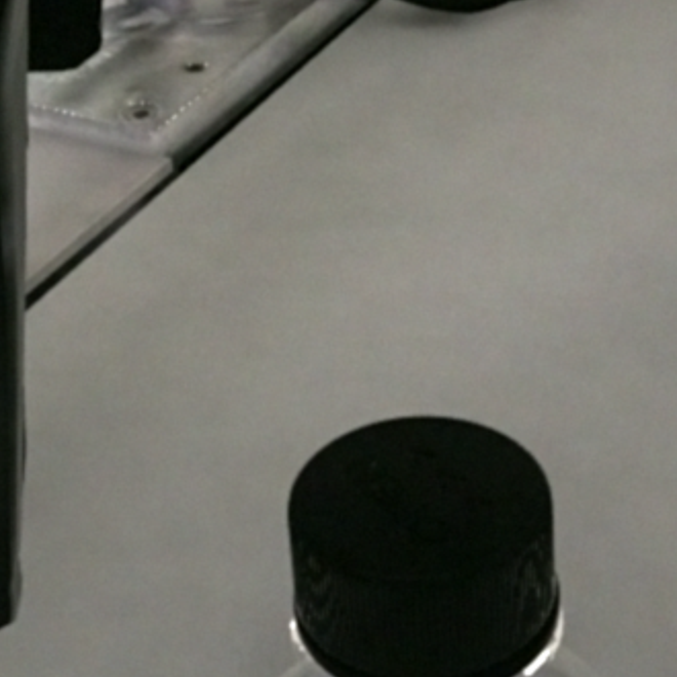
How far back from the lens is the spot at <673, 19>?
(A) 26.2 inches (B) 14.6 inches

(A) 26.2 inches

How far is the spot at <171, 575> from me, looking through this camera?
(A) 2.5 inches (B) 18.2 inches (C) 9.4 inches (D) 4.9 inches

(B) 18.2 inches

depth of the spot at <540, 179> relative to the spot at <323, 526>, how much more
(A) 14.2 inches (B) 1.8 inches (C) 7.1 inches (D) 3.5 inches

(A) 14.2 inches

The spot at <253, 169> is how far from the camera?
(A) 88.4 inches (B) 45.9 inches (C) 12.4 inches (D) 23.8 inches

(D) 23.8 inches

